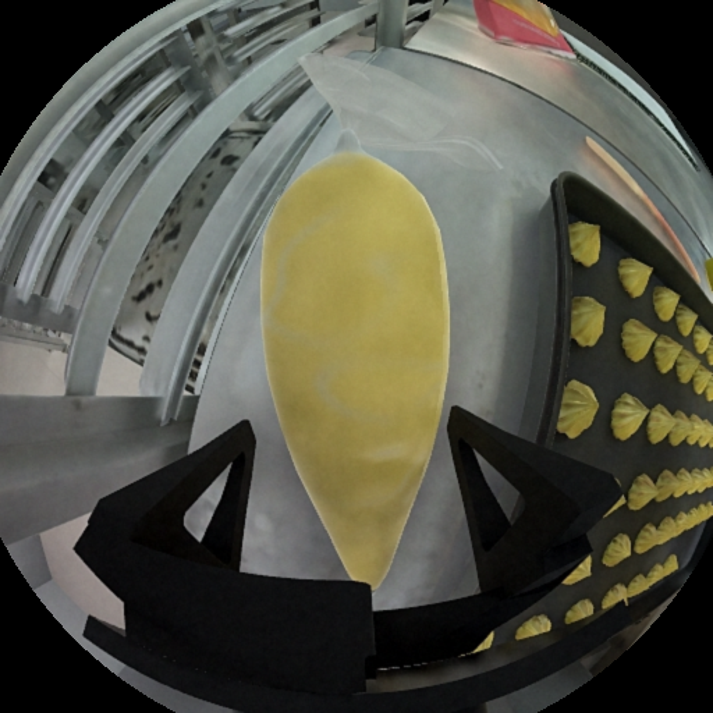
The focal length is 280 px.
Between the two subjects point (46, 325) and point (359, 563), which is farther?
point (46, 325)

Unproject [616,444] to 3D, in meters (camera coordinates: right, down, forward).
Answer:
(0.195, 0.066, 0.133)

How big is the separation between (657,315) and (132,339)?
30.58 inches

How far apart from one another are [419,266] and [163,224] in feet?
2.06

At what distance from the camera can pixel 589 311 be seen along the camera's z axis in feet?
0.40

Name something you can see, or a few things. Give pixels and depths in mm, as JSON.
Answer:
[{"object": "black baking tray", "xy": [546, 326], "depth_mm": 134}, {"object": "piping bag", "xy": [373, 254], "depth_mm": 72}, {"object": "yellow dough flower", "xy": [639, 277], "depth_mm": 127}]

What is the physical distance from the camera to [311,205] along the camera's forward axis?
74mm

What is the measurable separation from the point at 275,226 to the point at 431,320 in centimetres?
5.9

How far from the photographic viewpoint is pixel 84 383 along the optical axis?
0.286ft

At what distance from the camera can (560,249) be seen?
0.400ft

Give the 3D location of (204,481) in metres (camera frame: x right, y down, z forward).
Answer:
(-0.048, 0.039, 0.071)

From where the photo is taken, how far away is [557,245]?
4.83 inches

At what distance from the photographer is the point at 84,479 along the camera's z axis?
2.71 inches

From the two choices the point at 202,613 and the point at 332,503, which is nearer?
the point at 202,613

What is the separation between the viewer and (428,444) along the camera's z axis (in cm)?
9.4

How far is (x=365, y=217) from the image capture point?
7.2 cm

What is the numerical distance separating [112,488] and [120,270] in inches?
4.25

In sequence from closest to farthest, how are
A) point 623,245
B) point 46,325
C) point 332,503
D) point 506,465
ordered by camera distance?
1. point 506,465
2. point 332,503
3. point 623,245
4. point 46,325
